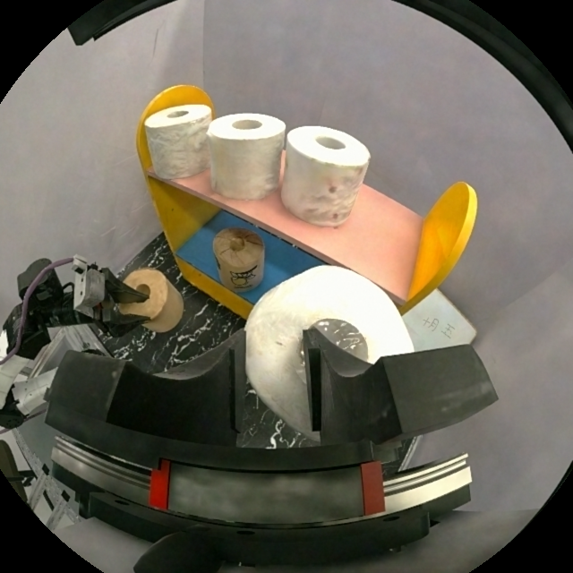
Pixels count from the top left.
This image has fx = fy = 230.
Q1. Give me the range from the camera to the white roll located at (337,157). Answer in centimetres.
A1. about 23 cm

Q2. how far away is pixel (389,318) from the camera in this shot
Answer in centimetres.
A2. about 14 cm

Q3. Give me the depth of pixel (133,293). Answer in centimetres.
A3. about 35 cm

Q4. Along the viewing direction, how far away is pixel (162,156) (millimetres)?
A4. about 292 mm

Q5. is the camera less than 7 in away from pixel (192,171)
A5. no

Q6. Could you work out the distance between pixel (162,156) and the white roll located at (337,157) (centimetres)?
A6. about 26 cm

